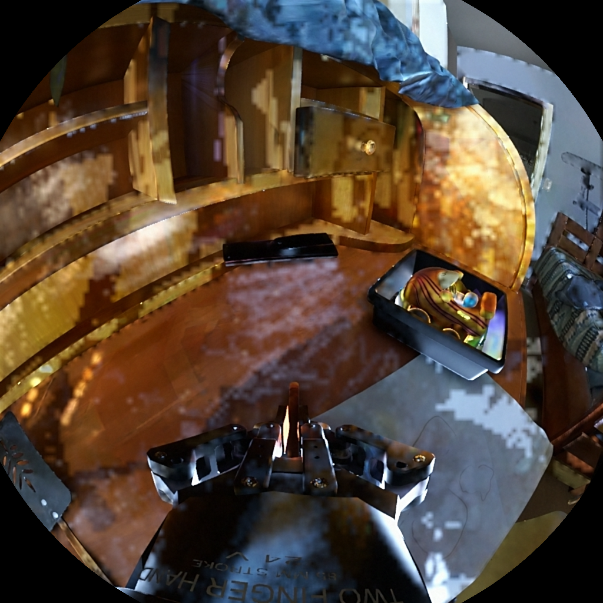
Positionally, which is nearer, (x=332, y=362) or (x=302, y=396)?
(x=302, y=396)

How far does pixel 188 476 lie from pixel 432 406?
0.679 ft

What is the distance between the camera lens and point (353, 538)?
2.8 cm

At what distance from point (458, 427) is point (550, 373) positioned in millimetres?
1605

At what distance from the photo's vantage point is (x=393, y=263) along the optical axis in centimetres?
40.3

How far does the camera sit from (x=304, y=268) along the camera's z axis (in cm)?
37.7

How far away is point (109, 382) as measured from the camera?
7.54 inches

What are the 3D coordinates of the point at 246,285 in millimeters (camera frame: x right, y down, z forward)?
(-81, -24, 337)

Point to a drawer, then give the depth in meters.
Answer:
(320, 154), 0.222 meters

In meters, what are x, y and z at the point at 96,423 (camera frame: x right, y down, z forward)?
(-0.208, 0.124, 0.151)

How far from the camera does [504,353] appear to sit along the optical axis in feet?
0.56

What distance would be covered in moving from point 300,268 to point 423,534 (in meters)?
0.37

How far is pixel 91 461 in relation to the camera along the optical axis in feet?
0.39

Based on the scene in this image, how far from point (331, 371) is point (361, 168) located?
10.57 inches

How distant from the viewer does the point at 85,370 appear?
196 mm

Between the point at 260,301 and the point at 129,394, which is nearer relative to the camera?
the point at 129,394

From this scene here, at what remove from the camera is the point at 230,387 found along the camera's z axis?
0.21m

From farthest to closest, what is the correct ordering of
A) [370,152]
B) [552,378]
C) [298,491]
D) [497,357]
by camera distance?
[552,378]
[370,152]
[497,357]
[298,491]
